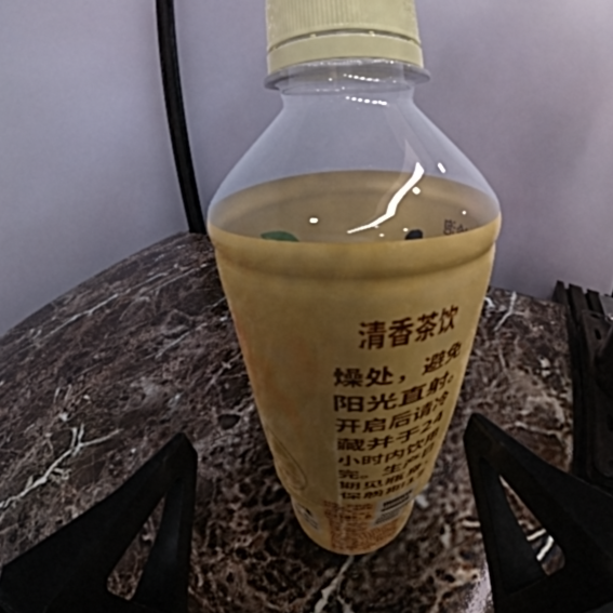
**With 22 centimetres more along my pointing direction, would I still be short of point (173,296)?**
Yes.

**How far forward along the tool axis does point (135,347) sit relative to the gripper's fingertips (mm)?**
180 millimetres.

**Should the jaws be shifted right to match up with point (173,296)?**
No.

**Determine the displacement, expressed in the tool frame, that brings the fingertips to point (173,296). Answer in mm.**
185 millimetres to the left / 98 millimetres down / 284 millimetres forward.

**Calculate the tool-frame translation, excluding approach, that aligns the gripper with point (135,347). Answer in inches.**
7.6 inches to the left / 4.0 inches down.

